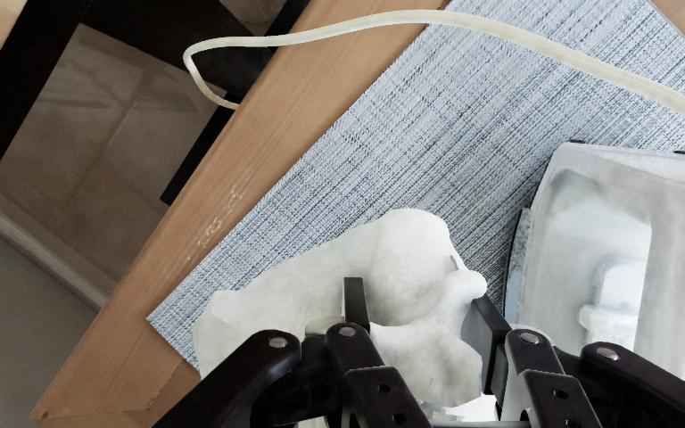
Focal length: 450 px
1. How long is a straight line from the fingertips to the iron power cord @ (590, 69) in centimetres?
about 12.1cm
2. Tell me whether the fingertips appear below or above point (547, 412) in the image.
above
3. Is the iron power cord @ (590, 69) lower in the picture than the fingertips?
no
